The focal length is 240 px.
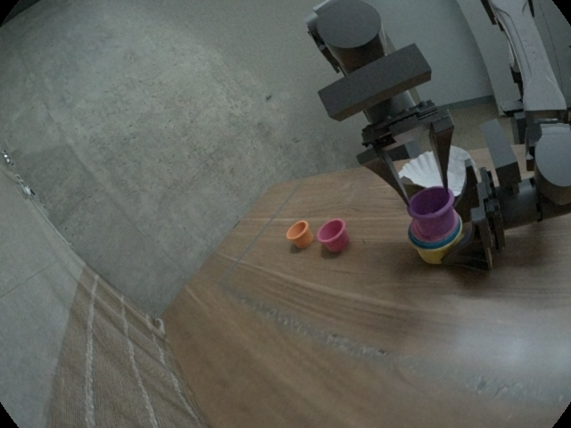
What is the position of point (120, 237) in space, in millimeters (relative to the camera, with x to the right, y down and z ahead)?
(-565, 81, 670)

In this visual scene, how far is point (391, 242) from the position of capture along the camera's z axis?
1.278ft

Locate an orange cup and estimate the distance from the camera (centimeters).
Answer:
[294, 233], 56.5 centimeters

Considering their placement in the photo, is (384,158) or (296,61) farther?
(296,61)

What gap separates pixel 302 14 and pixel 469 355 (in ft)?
6.098

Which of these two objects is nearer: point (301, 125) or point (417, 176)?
point (417, 176)

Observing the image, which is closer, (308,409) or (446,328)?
(446,328)

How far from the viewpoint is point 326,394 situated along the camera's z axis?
0.810 ft

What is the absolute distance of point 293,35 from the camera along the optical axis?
3.805 feet

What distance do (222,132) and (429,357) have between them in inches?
38.09

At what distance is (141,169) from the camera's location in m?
0.717

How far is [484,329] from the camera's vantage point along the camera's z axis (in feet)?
0.598

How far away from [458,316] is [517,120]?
0.540 meters

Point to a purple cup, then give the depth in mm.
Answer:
(439, 222), 248 mm

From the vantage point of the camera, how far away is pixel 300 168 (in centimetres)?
116.0

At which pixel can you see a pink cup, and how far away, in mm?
(335, 241), 440 mm

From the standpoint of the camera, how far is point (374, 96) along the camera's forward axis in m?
0.155

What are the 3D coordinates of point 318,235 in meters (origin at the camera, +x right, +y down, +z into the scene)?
(0.065, 0.044, 0.469)

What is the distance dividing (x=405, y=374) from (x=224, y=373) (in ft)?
1.071

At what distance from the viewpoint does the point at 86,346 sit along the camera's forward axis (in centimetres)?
25.5
